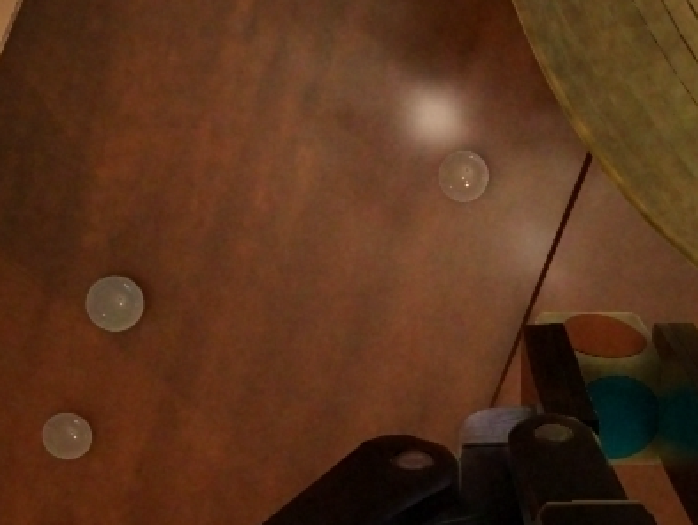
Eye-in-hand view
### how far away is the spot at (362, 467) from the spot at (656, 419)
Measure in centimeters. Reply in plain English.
A straight line from the spot at (656, 419) to the spot at (362, 467) would be 6.5 cm long.

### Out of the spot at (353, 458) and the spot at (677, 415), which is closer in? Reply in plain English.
Of the spot at (677, 415) and the spot at (353, 458), the one nearer the lens is the spot at (353, 458).

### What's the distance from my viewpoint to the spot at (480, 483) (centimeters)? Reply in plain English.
The depth at the spot at (480, 483) is 12.1 cm.

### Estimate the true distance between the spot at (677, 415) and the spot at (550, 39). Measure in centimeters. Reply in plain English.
The direct distance between the spot at (677, 415) and the spot at (550, 39) works out to 7.8 cm.

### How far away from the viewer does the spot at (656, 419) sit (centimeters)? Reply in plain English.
The camera is separated from the spot at (656, 419) by 15.7 cm.

